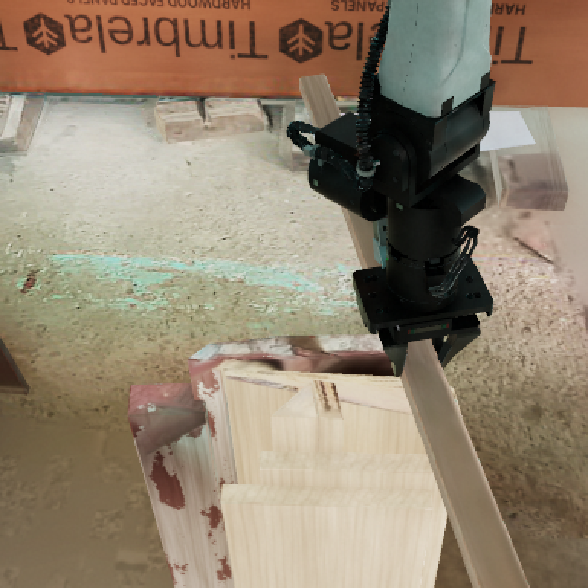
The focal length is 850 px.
### If I'm looking through this camera, how far away is the gray block located at <6, 127>?
Close to 200 centimeters.

### Estimate how far from the lens the brown wooden stick located at <487, 544> is.
Close to 64 centimeters.

### The pale wood offcuts located at <338, 564> or point <268, 46>: which one is farther away from the camera?
Point <268, 46> is deeper.

### Find the distance between the brown wooden stick located at <487, 544> and point <417, 174>.
Straight line: 27 centimeters.

### how far is it point <126, 31> to the pale wood offcuts located at <338, 564>
143 centimeters

### Estimate the camera's range to point <170, 439>.
90 centimeters or so.

